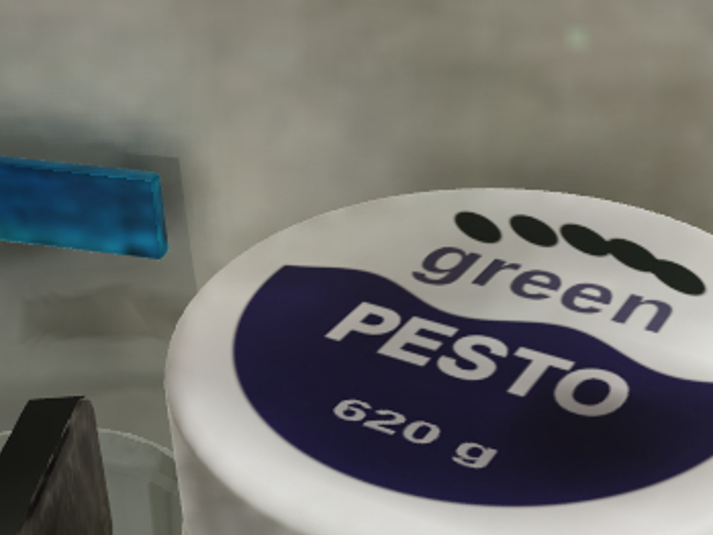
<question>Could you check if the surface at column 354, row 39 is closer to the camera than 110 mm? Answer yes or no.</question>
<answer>No</answer>
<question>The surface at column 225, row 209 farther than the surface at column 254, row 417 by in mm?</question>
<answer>109</answer>
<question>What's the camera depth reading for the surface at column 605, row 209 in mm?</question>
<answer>169</answer>
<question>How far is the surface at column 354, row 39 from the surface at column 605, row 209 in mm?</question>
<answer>65</answer>
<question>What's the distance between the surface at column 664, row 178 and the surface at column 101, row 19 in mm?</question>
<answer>101</answer>
